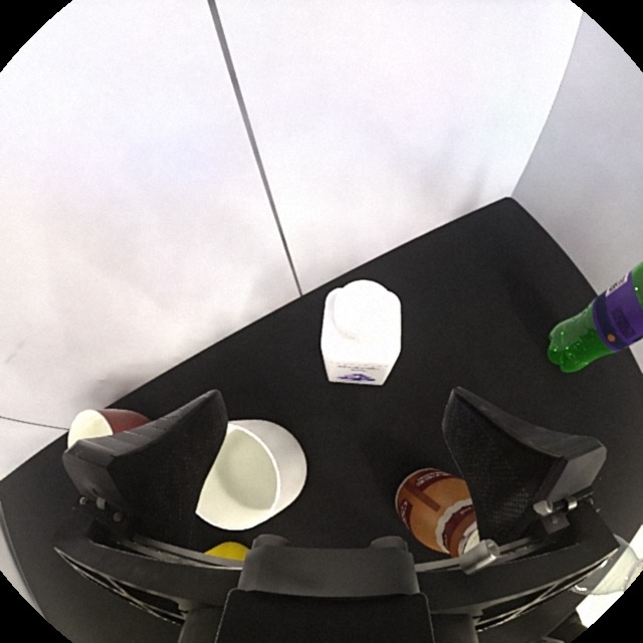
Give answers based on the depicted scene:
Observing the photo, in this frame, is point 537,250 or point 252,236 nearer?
point 252,236

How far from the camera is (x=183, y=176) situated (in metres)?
0.135

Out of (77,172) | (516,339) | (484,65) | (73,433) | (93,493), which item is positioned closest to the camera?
(93,493)

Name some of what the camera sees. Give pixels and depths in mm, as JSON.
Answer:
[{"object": "white container", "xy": [372, 327], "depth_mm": 166}, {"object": "green soda bottle", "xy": [595, 327], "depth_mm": 178}]

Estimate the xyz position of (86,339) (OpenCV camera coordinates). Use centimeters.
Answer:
(-20.7, 1.6, 18.6)

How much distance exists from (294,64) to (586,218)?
429mm

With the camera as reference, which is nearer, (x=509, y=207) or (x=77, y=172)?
(x=77, y=172)

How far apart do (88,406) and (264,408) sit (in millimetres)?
247

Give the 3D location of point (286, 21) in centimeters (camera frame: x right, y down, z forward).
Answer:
(-1.7, -14.9, 8.1)

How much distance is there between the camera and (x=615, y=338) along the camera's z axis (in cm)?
15.5

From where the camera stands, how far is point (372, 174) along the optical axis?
0.213 metres

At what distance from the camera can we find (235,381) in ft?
0.949

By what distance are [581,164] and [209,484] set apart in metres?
0.585

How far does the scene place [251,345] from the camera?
304 mm

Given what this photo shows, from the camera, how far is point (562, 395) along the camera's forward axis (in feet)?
0.797

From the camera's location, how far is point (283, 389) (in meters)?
0.282

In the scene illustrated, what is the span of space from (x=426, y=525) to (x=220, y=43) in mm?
295

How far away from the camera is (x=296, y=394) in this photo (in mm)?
279
